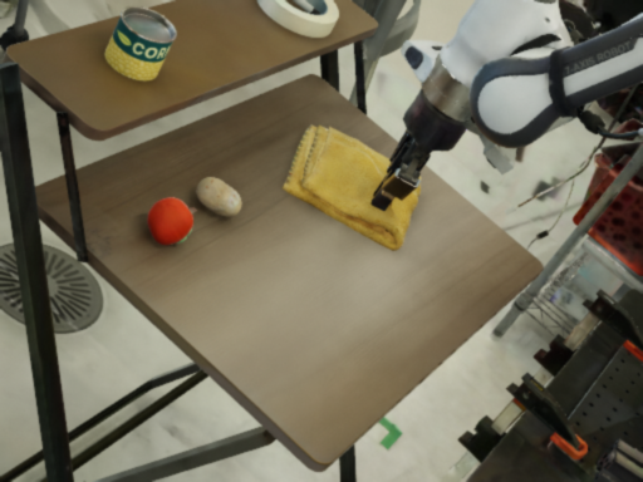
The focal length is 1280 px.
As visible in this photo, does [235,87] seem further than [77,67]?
Yes

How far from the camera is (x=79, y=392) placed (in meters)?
2.210

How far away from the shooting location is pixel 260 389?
1.352 metres

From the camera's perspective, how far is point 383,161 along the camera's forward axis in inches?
70.00

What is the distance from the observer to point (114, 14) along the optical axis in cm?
318.7

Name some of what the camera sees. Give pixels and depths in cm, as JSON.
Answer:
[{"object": "yellow towel", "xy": [343, 175], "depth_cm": 170.3}, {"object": "red tomato toy", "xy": [165, 220], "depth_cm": 142.4}, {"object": "toy potato", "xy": [229, 198], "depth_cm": 151.9}]

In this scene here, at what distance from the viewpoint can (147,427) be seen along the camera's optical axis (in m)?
2.225

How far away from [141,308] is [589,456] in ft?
1.690

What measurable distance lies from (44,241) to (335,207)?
0.972m

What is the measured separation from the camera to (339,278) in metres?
1.563

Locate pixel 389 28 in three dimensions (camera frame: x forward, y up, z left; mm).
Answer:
(2650, 441, -142)

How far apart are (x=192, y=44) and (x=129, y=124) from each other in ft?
0.699

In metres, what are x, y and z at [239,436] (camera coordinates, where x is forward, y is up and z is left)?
(1.378, -0.210, 0.089)

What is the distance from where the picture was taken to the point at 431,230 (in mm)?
1741

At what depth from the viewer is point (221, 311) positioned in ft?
4.638

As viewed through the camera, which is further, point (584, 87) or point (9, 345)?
point (9, 345)

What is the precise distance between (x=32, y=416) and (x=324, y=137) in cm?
74.6

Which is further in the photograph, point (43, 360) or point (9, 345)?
point (9, 345)
